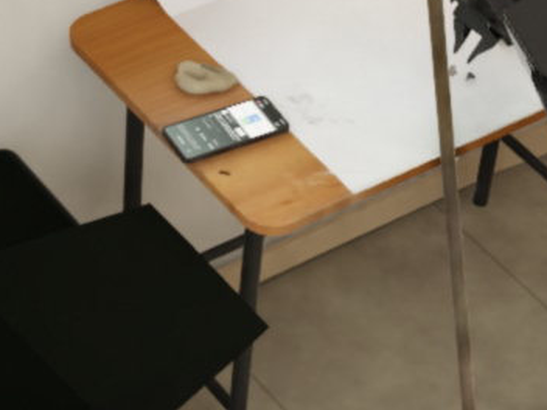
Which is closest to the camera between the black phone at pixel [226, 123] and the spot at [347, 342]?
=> The black phone at pixel [226, 123].
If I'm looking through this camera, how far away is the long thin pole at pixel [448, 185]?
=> 9 ft.
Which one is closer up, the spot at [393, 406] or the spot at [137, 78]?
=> The spot at [137, 78].
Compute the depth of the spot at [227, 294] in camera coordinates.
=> 9 ft.
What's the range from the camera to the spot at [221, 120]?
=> 9 ft.
